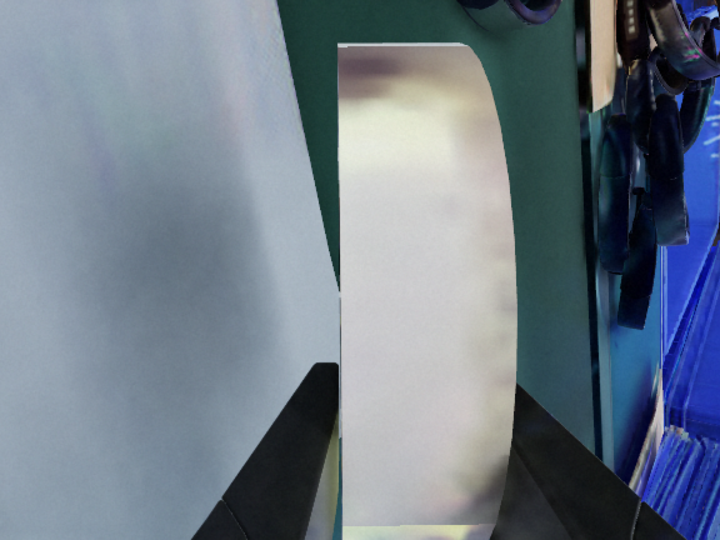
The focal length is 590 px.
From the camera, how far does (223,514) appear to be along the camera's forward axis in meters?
0.065

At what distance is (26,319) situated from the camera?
0.163 meters

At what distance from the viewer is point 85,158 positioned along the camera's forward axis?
0.570ft

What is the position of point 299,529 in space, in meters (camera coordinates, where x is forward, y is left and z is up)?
(0.063, 0.007, -0.028)

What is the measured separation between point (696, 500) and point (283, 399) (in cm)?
70.9

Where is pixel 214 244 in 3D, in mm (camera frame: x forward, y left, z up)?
(215, 53, 9)

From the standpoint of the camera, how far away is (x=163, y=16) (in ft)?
0.628

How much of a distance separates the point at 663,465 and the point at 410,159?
86.1 cm

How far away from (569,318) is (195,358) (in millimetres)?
469

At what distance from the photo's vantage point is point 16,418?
16.3 centimetres

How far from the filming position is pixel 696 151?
1506mm

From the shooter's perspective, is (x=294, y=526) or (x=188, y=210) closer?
(x=294, y=526)

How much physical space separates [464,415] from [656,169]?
577 mm

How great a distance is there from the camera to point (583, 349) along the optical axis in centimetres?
64.3

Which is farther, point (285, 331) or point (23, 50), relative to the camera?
point (285, 331)

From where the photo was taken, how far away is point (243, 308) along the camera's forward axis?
0.228 metres

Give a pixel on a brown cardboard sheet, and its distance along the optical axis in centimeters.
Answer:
(600, 66), 57.2 centimeters

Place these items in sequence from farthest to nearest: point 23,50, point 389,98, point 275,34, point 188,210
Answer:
1. point 275,34
2. point 188,210
3. point 23,50
4. point 389,98
